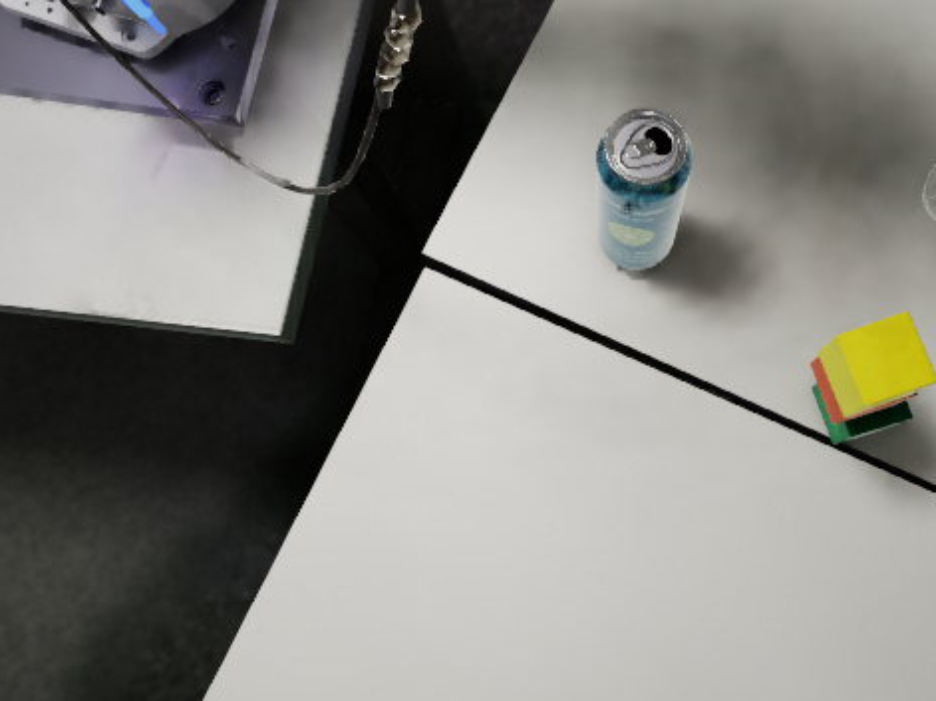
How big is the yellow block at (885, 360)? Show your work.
Actual size ≈ 6.5 cm
Edge pixels: (828, 381), (923, 347)
Size in pixels = √((923 - 828)² + (381 - 347)²) = 101 px
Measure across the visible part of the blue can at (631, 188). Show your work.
Actual size ≈ 6.3 cm
Edge pixels: (596, 188), (687, 188)
Size in pixels = 687 - 596 = 91 px
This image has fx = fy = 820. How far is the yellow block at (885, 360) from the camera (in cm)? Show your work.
Distance from the camera = focal length · actual size / size in pixels = 820 · 6.5 / 101 = 52.8 cm
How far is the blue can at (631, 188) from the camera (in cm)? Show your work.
Distance from the camera = focal length · actual size / size in pixels = 820 · 6.3 / 91 = 56.8 cm
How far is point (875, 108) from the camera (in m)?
0.718
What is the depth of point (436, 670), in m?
0.646
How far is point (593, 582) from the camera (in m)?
0.653
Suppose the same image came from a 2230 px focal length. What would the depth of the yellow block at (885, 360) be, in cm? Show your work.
Distance from the camera = focal length · actual size / size in pixels = 2230 · 6.5 / 101 = 143.5 cm
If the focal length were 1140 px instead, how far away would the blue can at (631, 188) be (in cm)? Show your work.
Distance from the camera = focal length · actual size / size in pixels = 1140 · 6.3 / 91 = 78.9 cm
